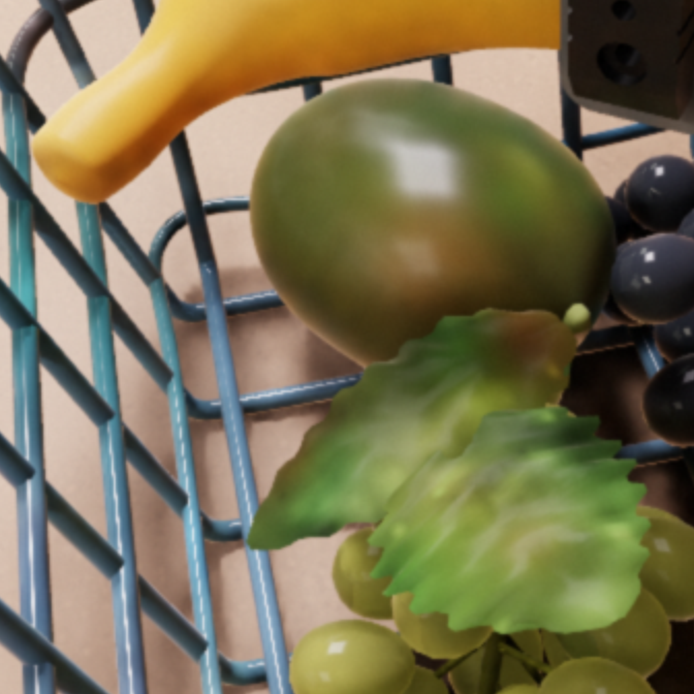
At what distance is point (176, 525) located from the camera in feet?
0.923

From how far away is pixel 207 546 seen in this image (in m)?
0.277

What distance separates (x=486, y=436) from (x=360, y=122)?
75 mm

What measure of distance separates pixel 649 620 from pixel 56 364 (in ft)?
0.336

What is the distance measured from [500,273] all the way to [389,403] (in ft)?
0.127

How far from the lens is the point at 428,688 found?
231 mm

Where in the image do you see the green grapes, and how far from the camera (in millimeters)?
[513, 542], 202 millimeters

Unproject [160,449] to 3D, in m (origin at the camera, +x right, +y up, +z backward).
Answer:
(-0.039, -0.021, -0.294)

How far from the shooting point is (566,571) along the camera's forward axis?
20.0 cm

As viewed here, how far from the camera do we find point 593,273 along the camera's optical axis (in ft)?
0.844

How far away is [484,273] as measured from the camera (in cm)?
24.8

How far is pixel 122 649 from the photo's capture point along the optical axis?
0.216 meters

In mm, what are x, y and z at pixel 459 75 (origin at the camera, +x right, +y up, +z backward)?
(29, 70, -366)

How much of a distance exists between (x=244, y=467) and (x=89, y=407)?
1.90 inches

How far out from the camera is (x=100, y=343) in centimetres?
25.7

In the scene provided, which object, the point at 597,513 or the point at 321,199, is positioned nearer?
the point at 597,513

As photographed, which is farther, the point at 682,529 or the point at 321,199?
the point at 321,199

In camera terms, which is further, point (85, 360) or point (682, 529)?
point (85, 360)
